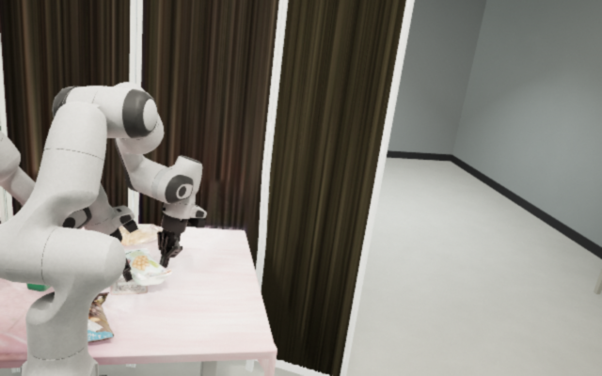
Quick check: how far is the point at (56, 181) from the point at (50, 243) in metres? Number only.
0.11
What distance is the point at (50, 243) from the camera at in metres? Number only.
0.95
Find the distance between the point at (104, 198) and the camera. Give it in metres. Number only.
1.41
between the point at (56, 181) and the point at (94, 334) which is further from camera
point at (94, 334)
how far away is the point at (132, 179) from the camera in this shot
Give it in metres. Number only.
1.47
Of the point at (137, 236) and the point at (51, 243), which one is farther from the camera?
point at (137, 236)
